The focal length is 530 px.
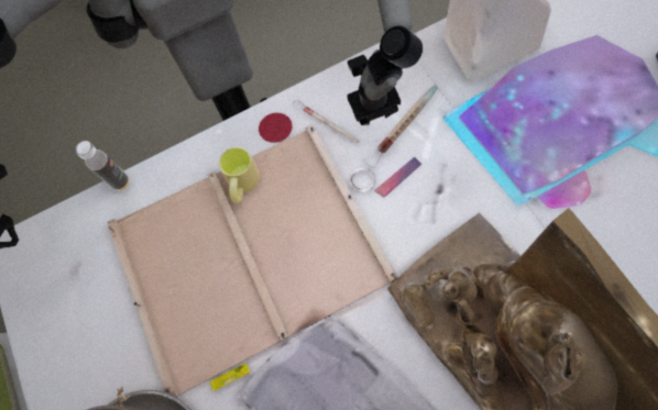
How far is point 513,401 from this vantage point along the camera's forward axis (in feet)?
3.448

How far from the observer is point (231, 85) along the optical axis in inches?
55.69

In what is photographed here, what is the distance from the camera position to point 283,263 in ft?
4.017

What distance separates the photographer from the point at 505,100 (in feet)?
4.319

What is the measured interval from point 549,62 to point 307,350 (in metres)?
0.928

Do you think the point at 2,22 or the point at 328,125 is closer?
the point at 2,22

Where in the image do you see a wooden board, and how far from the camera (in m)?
(242,257), 1.239 m

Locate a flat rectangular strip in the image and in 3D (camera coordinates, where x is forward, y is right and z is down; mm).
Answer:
(407, 172), at (1287, 192, -80)

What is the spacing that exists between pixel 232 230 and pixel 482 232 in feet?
1.898

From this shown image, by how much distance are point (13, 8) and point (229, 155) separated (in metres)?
0.522

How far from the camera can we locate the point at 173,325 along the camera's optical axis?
1.191 metres

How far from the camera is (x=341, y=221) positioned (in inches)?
49.25

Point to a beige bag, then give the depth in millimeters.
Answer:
(486, 14), 1173 millimeters

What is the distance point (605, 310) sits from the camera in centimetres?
82.0

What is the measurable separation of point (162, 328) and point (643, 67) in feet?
4.299

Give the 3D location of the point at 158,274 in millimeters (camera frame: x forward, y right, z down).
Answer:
(1241, -404, 165)

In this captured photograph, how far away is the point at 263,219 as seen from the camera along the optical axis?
4.170ft

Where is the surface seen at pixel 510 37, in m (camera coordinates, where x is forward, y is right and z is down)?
(1.266, 0.433, -0.400)

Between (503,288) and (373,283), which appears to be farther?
(373,283)

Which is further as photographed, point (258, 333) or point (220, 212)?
point (220, 212)
